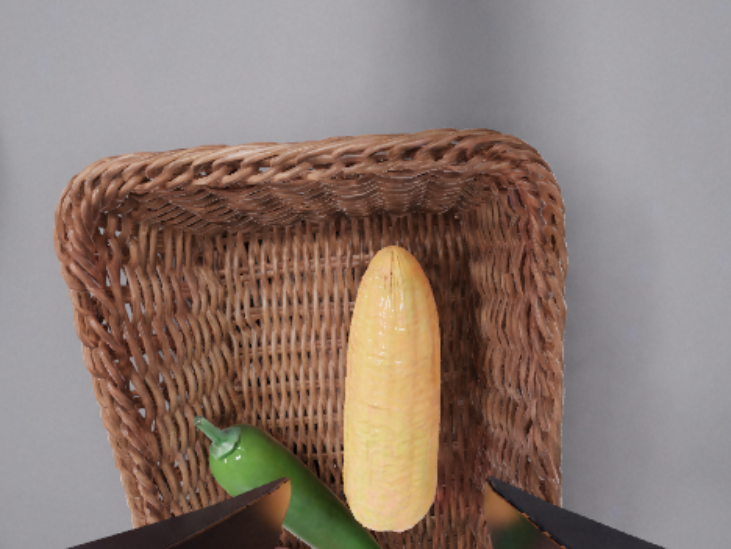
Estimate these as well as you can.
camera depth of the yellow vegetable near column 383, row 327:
202 millimetres
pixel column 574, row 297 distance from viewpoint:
248 millimetres
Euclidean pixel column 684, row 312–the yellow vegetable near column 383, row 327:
169 millimetres
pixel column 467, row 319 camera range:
242 millimetres
